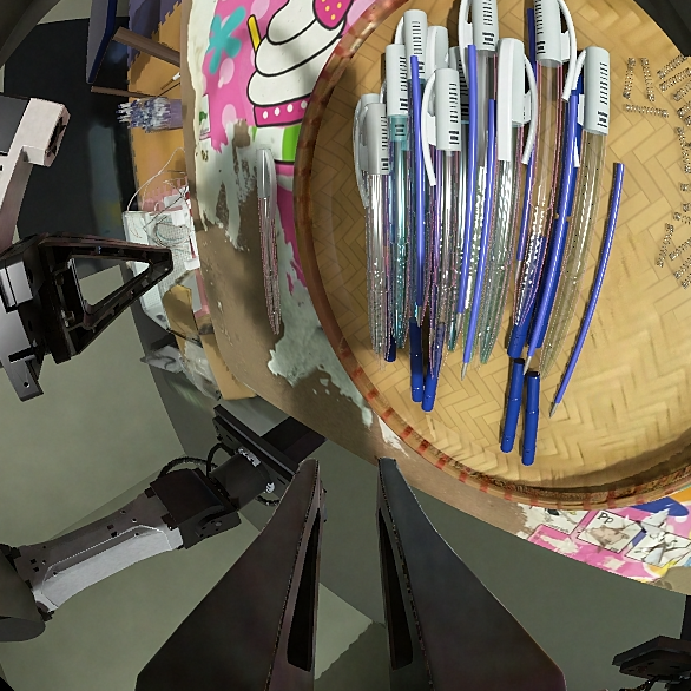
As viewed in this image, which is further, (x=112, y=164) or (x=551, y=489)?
(x=112, y=164)

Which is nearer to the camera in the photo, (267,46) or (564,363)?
(564,363)

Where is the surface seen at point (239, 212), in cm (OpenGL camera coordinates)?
(-8.4, 10.5, -24.5)

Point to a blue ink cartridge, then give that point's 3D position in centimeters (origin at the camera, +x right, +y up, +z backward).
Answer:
[571, 129], at (8.0, 7.6, -8.4)

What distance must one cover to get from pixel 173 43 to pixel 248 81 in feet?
3.08

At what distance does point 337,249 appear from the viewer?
191 mm

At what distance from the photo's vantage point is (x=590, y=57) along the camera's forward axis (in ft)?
0.21

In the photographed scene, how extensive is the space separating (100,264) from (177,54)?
3.226ft

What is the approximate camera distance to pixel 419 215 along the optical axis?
0.426 feet

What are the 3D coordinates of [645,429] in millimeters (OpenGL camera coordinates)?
(141, -42, -112)

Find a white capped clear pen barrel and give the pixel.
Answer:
(446,234)

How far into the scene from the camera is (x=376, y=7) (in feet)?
0.31

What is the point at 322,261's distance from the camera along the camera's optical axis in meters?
0.20

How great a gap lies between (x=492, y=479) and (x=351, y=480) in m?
0.81

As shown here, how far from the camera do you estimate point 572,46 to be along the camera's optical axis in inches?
2.59

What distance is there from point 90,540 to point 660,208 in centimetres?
47.6

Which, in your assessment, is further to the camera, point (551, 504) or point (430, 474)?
point (430, 474)

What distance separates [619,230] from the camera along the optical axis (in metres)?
0.09

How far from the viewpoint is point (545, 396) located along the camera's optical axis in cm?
14.5
